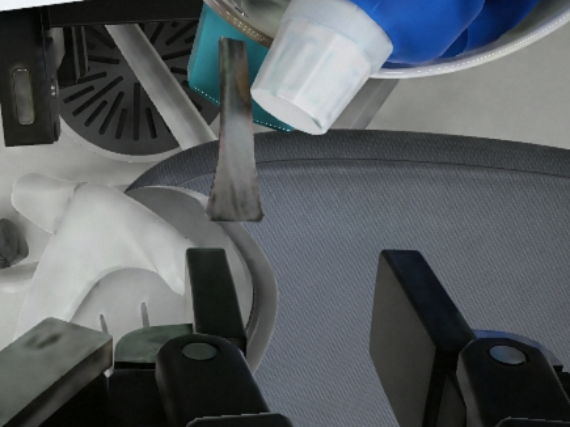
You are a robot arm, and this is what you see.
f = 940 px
Q1. In the direction the fingers point, how far is the metal utensil @ (235, 130) ahead of the jaws?
A1. Along the gripper's pointing direction, the metal utensil @ (235, 130) lies ahead of the fingertips by 0.051 metres.

Q2. Sighting down the gripper, is the metal utensil @ (235, 130) within 0.009 metres of that line? True or false?
A2. False

Q3. How far ahead along the tool axis is the spot at (126, 322) from the TCP?
A3. The approach-axis offset between the TCP and the spot at (126, 322) is 0.317 metres.

Q4. how far forward along the gripper's axis is the spot at (1, 59) relative to the finger tips
A4. The remaining forward travel before the fingers are even with the spot at (1, 59) is 0.130 metres.

Q5. Does pointing the jaws straight at the spot at (126, 322) require an upward or a downward shift in the gripper camera image?
A5. Judging by the wrist camera, the tool tip reaches alignment with the spot at (126, 322) by moving down.

